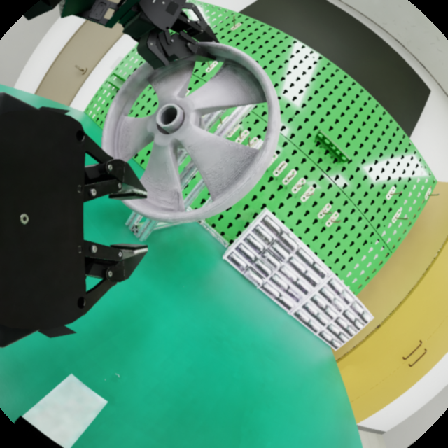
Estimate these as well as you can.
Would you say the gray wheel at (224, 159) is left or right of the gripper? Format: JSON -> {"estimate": "right"}
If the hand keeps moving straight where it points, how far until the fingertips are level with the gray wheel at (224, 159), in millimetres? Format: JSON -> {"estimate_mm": 103}
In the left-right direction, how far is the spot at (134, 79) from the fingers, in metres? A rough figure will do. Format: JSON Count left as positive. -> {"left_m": 0.09}
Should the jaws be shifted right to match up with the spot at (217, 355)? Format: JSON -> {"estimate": true}
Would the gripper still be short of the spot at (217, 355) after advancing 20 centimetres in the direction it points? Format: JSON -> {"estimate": false}
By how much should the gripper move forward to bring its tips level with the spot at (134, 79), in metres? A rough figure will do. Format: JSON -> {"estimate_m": 0.09}
